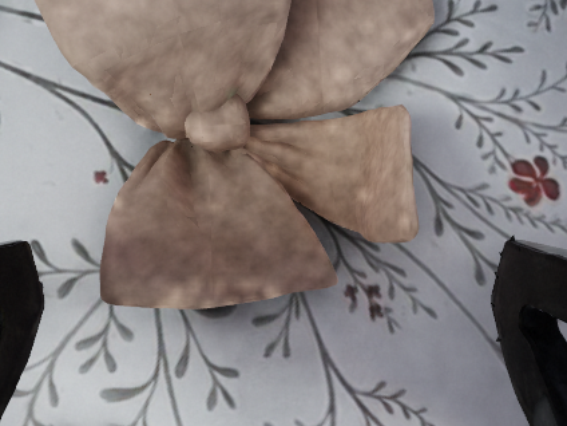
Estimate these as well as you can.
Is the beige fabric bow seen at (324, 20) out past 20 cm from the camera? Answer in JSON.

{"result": false}

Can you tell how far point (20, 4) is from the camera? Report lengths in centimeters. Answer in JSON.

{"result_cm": 14}

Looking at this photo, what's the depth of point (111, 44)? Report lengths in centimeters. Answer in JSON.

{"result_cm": 10}

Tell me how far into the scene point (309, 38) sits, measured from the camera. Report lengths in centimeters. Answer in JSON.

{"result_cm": 13}

